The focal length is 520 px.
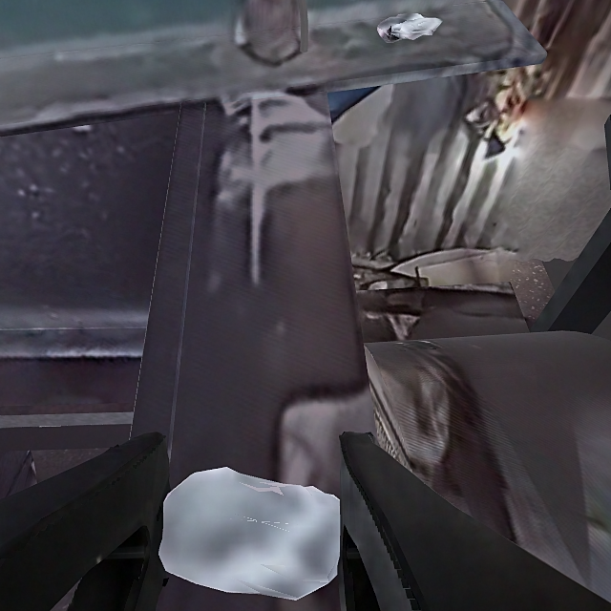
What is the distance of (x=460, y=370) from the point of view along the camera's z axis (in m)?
0.288

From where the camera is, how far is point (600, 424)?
0.238m

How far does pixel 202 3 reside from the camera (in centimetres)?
21.2

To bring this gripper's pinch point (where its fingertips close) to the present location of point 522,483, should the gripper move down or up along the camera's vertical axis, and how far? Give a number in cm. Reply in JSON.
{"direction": "down", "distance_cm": 4.8}

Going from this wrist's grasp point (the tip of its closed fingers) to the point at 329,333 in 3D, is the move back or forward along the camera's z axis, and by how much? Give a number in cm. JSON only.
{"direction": "forward", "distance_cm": 6.3}

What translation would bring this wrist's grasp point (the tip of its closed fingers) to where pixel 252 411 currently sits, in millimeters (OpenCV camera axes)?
(-5, 1, 48)

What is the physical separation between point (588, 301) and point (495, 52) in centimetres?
40.9

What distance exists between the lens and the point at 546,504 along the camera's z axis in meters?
0.204

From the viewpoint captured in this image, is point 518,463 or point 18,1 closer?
point 18,1

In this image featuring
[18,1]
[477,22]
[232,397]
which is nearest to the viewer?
[232,397]

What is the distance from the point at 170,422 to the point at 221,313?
3.5 cm

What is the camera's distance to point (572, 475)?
0.703 ft

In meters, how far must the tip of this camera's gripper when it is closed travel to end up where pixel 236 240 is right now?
0.096

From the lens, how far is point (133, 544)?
68mm

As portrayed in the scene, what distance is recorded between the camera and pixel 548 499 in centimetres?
20.6

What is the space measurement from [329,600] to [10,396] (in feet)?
1.426

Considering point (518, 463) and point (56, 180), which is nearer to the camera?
point (518, 463)

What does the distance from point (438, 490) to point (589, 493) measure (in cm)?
6.0

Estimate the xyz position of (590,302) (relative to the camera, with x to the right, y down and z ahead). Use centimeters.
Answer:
(31.0, -0.4, 56.1)

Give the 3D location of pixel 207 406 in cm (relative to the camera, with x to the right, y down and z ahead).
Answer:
(-2.4, 2.5, 12.9)

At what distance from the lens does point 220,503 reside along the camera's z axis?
76mm

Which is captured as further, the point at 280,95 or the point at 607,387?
the point at 607,387

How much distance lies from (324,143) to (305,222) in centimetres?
4.4

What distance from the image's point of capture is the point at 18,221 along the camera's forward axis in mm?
374

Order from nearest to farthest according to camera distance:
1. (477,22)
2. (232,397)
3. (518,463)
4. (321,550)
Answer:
(321,550) → (232,397) → (518,463) → (477,22)

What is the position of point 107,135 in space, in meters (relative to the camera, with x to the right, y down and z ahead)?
(-0.123, -0.106, 0.321)

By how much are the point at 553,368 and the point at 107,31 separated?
0.272m
